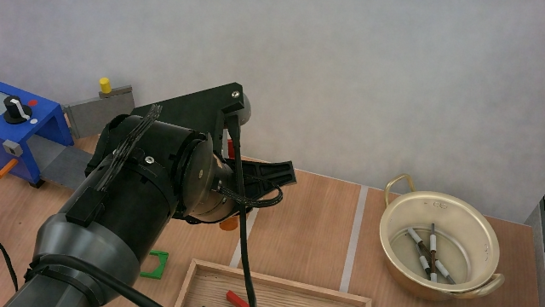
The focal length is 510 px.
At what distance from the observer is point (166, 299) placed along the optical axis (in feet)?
2.341

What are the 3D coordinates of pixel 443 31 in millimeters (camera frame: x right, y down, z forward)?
(208, -148, 623)

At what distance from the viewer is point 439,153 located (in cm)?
76.6

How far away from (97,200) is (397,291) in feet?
1.844

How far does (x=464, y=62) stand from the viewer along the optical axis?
2.116 ft

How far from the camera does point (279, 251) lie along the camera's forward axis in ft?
2.531

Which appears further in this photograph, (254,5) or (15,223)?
(15,223)

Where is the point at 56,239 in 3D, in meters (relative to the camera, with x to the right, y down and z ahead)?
(-0.113, 0.045, 0.267)

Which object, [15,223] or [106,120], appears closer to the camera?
[15,223]

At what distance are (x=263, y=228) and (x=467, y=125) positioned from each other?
33.7 centimetres

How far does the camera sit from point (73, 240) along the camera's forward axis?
26.6cm

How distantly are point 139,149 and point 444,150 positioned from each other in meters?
0.561

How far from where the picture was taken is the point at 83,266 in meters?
0.229

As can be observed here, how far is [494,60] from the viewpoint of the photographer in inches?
24.83

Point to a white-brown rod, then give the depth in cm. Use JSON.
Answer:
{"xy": [433, 274], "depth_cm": 74.2}

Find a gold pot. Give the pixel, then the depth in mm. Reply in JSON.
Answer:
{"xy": [452, 217], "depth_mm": 778}

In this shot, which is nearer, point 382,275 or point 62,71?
point 382,275

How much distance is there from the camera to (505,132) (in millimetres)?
704

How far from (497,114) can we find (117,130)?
0.539m
